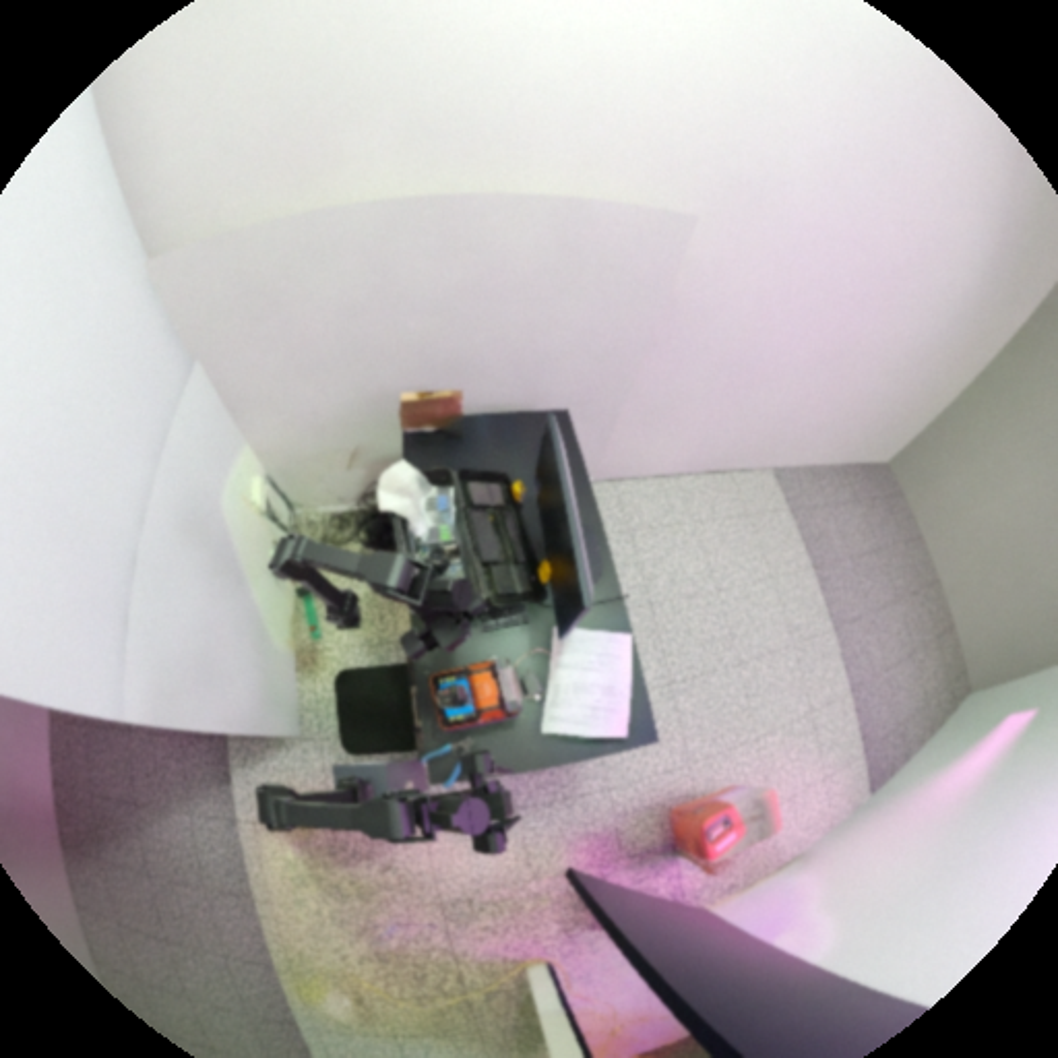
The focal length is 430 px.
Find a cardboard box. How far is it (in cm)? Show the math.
Location: (439, 406)
Opposite edges: (399, 416), (462, 416)
Size in the image = 462 - 399 = 63 px
Real size ≈ 20.0 cm
Distance = focal length × real size / size in the image = 430 × 20.0 / 63 = 136.5 cm
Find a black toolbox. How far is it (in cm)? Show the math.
Location: (490, 565)
Opposite edges: (467, 469), (525, 603)
Size in the image = √((525 - 467)² + (603 - 469)²) = 146 px
Real size ≈ 40.9 cm
Distance = focal length × real size / size in the image = 430 × 40.9 / 146 = 120.5 cm
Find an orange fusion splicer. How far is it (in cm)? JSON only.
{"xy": [494, 682], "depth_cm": 93.0}
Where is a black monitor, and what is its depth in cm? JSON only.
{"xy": [581, 556], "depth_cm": 84.9}
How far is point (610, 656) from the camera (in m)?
1.083
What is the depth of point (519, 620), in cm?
111.7
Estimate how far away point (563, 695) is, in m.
1.019
